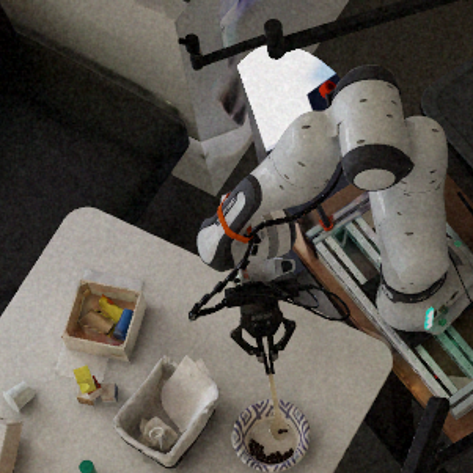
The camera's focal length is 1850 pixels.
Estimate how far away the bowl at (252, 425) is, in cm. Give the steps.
True span ≈ 15.2 cm
Edge pixels: (237, 418), (305, 452)
Apparent span = √((305 − 237)² + (452 − 418)²) = 76 px
Depth = focal length × true span ÷ apparent span = 1850 × 15.2 ÷ 76 = 370.0 cm
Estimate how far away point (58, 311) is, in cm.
376.2
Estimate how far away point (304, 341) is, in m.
3.705
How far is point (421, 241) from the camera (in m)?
3.291
